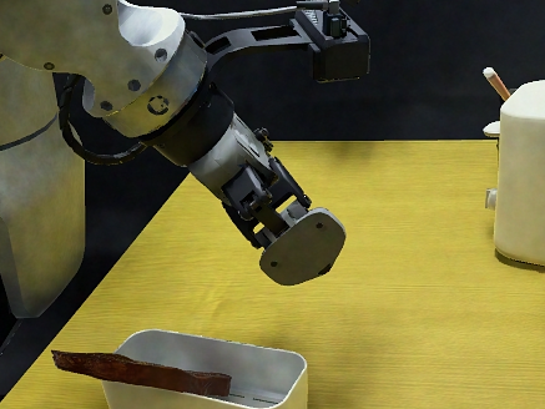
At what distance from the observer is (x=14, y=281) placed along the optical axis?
28.70 inches

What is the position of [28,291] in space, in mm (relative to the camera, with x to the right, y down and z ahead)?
(-243, 87, 743)

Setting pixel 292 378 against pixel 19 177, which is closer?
pixel 292 378

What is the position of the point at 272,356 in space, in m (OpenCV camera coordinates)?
(0.000, 0.118, 0.568)

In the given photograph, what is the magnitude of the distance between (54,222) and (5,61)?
165 mm

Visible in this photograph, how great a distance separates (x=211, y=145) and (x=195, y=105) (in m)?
0.029

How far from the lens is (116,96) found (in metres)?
0.429

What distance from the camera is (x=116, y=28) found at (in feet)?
1.324

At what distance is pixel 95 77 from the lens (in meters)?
0.418

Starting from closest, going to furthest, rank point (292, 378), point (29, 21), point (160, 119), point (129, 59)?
point (29, 21), point (129, 59), point (160, 119), point (292, 378)

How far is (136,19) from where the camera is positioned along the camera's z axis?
0.473 metres

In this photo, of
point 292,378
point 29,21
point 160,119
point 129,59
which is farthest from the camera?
point 292,378

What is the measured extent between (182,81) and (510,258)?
45.4cm

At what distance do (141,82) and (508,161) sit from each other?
411 mm

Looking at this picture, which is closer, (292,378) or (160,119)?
(160,119)

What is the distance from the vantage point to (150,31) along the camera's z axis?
1.476 ft

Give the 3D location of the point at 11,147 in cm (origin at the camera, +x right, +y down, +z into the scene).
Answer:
(-23.8, -5.2, 69.1)

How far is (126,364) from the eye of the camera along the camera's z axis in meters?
0.503

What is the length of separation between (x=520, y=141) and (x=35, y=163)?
457 mm

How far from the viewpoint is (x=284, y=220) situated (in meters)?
0.477

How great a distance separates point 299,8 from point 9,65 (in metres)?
0.326

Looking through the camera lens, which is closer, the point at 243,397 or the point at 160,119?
the point at 160,119

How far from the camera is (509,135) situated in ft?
2.274
